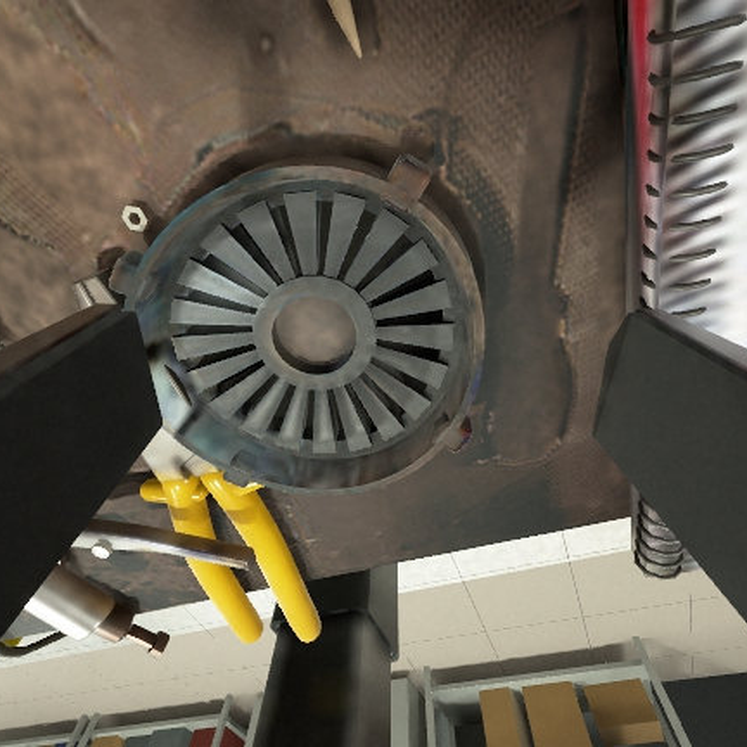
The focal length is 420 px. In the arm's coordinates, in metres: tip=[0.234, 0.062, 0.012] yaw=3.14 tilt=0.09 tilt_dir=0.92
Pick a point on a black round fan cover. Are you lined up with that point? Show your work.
Black round fan cover: pixel (429, 344)
Spot straight below the gripper: (383, 263)
Error right in the picture ≈ 0.016 m
Error up in the picture ≈ -0.025 m
Picture right, in the arm's axes = (cos(yaw), sin(yaw)) = (cos(3.14), sin(3.14)) = (-1.000, 0.002)
Picture up, in the arm's axes = (-sin(yaw), cos(yaw)) = (-0.002, -1.000)
Move = error right * picture right + error up * picture up = 0.016 * (-1.000, 0.002) + (-0.025) * (-0.002, -1.000) = (-0.016, 0.025) m
Target = tip + move = (0.234, 0.062) + (-0.016, 0.025) = (0.218, 0.087) m
Length of the move = sqrt((-0.016)^2 + 0.025^2) = 0.030 m
Lined up (within 0.02 m)? 0.030 >= 0.02, so no
